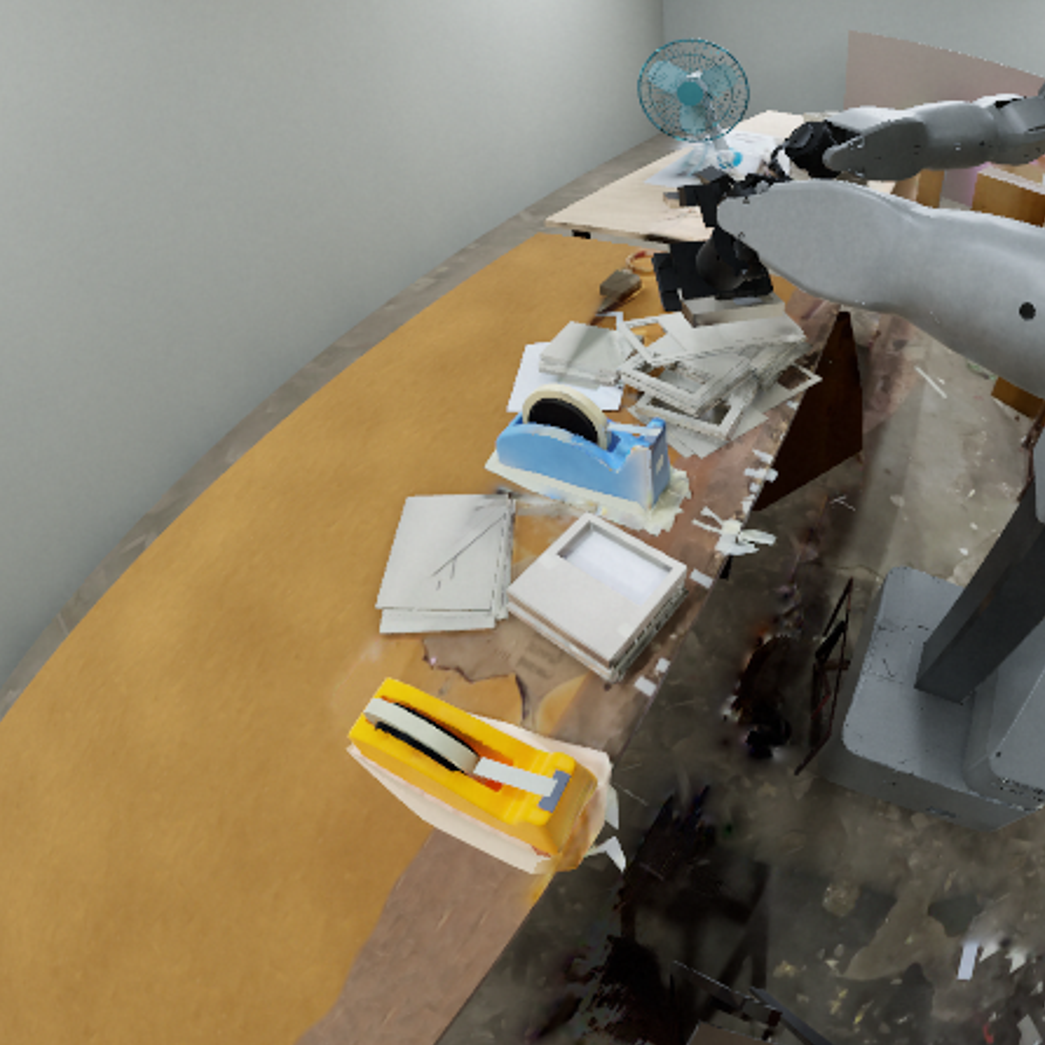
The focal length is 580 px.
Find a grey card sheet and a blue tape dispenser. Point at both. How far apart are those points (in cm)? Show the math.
Grey card sheet: at (448, 565), depth: about 57.9 cm
Blue tape dispenser: at (596, 483), depth: about 63.0 cm
Difference in the image plane: about 17.2 cm
Depth difference = 63.0 - 57.9 = 5.1 cm
Distance = sqrt(difference in the image plane^2 + depth difference^2) = sqrt(17.2^2 + 5.1^2) = 17.9 cm
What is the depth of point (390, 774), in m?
0.425
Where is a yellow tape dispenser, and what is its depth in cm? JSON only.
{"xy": [554, 818], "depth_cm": 33.8}
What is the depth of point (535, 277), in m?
1.044
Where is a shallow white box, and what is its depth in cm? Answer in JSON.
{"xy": [591, 579], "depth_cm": 52.7}
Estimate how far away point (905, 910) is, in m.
0.914
